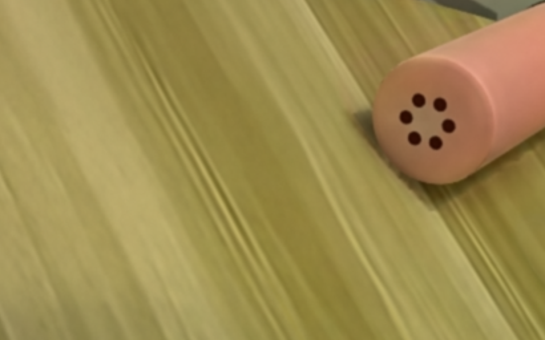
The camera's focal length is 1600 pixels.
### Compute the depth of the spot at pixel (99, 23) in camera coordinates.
53.3 centimetres.

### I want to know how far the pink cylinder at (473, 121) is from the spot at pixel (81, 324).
20.9 centimetres.

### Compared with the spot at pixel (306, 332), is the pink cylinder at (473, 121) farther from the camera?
Yes.

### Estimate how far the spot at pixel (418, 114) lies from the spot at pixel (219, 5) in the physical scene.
8.5 centimetres.

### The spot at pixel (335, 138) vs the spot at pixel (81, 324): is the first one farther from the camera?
Yes.

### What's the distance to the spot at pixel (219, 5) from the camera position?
59.9 centimetres.

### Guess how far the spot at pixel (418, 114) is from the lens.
59.0 centimetres.

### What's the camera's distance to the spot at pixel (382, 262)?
54.7 centimetres.

